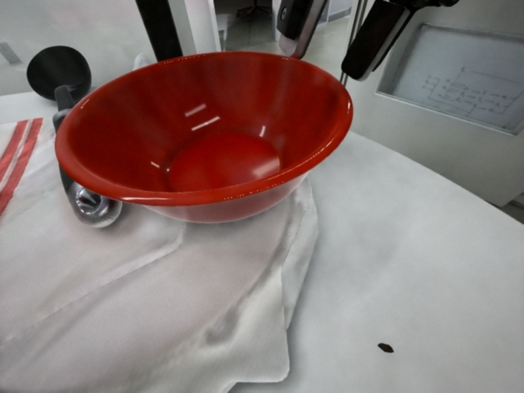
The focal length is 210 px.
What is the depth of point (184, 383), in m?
0.087
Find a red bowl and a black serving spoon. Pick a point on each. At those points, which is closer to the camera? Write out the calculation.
Red bowl: pixel (211, 106), depth ~ 19.2 cm
Black serving spoon: pixel (61, 67), depth ~ 29.3 cm
Compare the depths: 19.2 < 29.3
Answer: red bowl
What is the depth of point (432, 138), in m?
1.043
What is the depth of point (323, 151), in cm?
9.0
